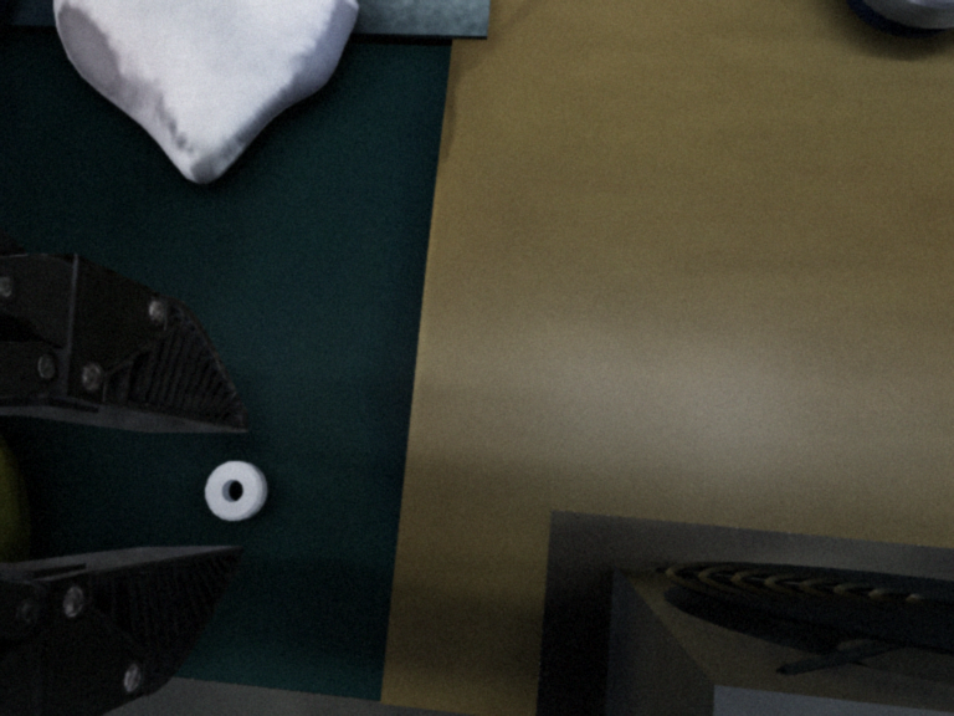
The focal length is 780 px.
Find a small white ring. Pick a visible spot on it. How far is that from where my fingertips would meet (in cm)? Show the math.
Where the fingertips would meet: at (198, 512), depth ≈ 19.2 cm
Small white ring: at (240, 470), depth ≈ 21.2 cm
Ahead = object depth - fingertip depth = 21.2 - 19.2 = 2.0 cm
Right of the fingertips ≈ 0.4 cm
Down from the fingertips ≈ -0.7 cm
Straight-line distance = √(ahead² + right² + down²) = √(2.0² + 0.4² + (-0.7)²) = 2.2 cm
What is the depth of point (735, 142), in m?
0.217
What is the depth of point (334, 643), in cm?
20.8
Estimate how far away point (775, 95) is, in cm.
21.8
